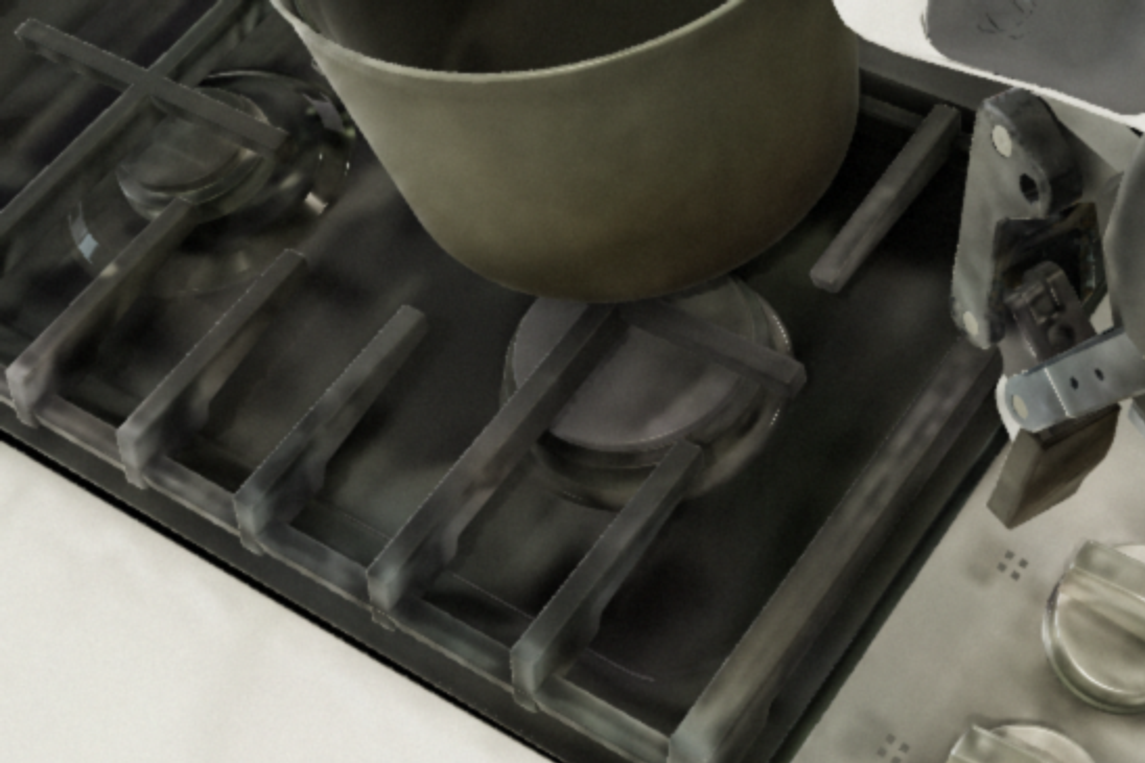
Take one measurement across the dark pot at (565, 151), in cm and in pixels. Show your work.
Real size ≈ 15.4 cm
Edge pixels: (374, 151), (846, 151)
Size in the image = 846 − 374 = 472 px
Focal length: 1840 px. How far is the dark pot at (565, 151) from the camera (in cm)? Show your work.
Distance = focal length × real size ÷ size in the image = 1840 × 15.4 ÷ 472 = 60.0 cm
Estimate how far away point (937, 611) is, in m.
0.57
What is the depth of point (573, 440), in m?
0.64
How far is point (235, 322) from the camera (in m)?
0.65
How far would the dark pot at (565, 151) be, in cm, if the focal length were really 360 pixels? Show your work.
Distance = focal length × real size ÷ size in the image = 360 × 15.4 ÷ 472 = 11.7 cm
